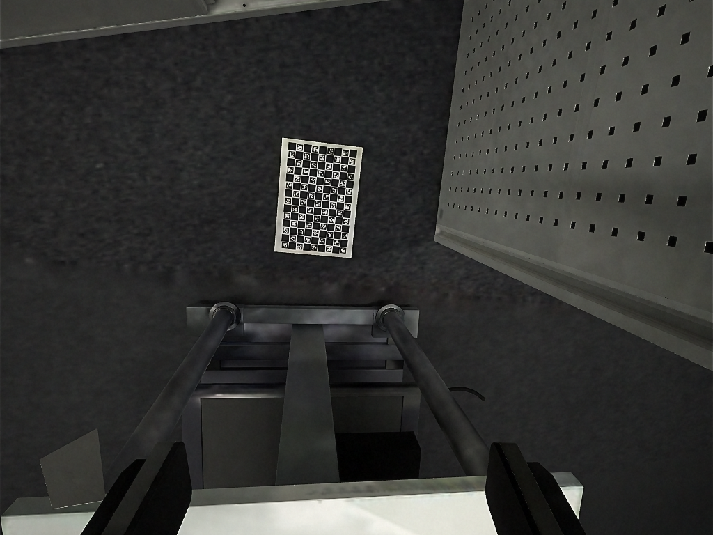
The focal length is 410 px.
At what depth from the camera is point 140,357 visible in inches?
44.78

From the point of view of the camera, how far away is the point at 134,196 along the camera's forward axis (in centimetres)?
105.2

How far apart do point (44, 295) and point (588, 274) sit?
1.234 metres

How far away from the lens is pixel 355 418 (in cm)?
87.3

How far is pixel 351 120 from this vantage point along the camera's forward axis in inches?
42.35

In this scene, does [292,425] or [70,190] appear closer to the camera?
[292,425]

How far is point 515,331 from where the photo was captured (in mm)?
1253

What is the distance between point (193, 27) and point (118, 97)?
24.7 cm

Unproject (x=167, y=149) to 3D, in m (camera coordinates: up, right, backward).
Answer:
(0.296, -0.474, -1.039)

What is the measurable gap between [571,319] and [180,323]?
1144mm

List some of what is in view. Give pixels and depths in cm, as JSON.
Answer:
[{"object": "calibration sheet", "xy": [316, 190], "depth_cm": 109.9}]

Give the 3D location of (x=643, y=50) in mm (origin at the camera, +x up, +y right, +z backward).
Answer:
(233, 308, -446)

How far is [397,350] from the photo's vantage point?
114.5 cm

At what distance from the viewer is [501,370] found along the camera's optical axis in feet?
4.181

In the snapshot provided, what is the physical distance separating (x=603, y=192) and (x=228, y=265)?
89.5cm

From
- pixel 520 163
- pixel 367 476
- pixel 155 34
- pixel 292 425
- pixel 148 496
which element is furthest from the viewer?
pixel 155 34

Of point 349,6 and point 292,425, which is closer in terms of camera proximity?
point 292,425

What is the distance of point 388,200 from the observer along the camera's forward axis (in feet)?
3.704
